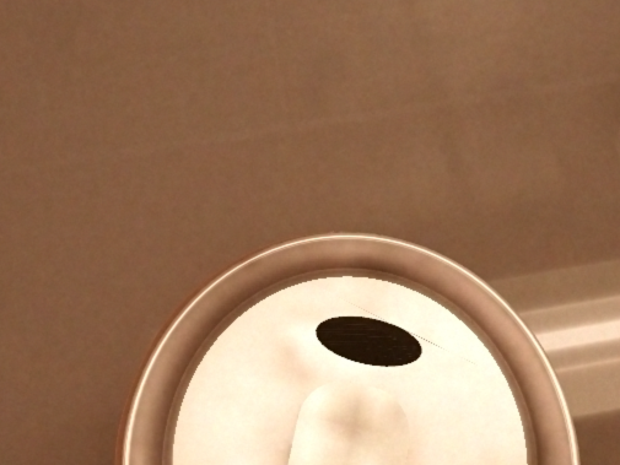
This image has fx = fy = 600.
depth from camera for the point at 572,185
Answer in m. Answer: I'd say 0.213 m.
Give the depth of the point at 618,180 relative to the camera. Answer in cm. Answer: About 21.3 cm from the camera.
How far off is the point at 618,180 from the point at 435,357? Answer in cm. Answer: 16.9 cm
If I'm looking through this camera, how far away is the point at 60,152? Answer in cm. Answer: I'd estimate 22.6 cm.
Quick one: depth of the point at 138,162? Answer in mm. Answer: 223 mm.
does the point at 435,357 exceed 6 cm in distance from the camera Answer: yes
